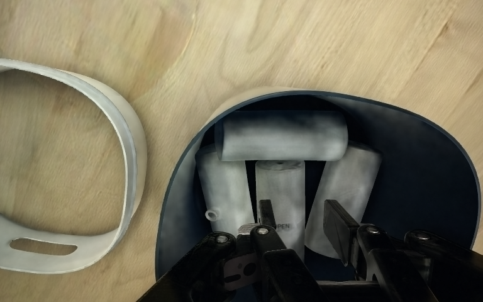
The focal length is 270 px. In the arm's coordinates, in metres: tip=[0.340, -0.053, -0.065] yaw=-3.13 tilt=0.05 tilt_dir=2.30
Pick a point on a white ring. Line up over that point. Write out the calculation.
White ring: at (127, 117)
Where the gripper would land: (293, 206)
Offset right in the picture ≈ -0.105 m
Offset up in the picture ≈ 0.057 m
Picture right, in the arm's axes = (cos(yaw), sin(yaw)) = (cos(-3.13), sin(-3.13)) = (-1.000, -0.012)
Picture up, in the arm's axes = (-sin(yaw), cos(yaw)) = (0.012, -1.000)
Move = offset right * picture right + offset up * picture up = -0.105 * (-1.000, -0.012) + 0.057 * (0.012, -1.000) = (0.106, -0.056) m
New position = tip + move = (0.340, -0.053) + (0.106, -0.056) = (0.446, -0.109) m
Length of the move = sqrt(0.106^2 + (-0.056)^2) = 0.120 m
Lined up before the move (within 0.02 m)? 0.120 >= 0.02, so no
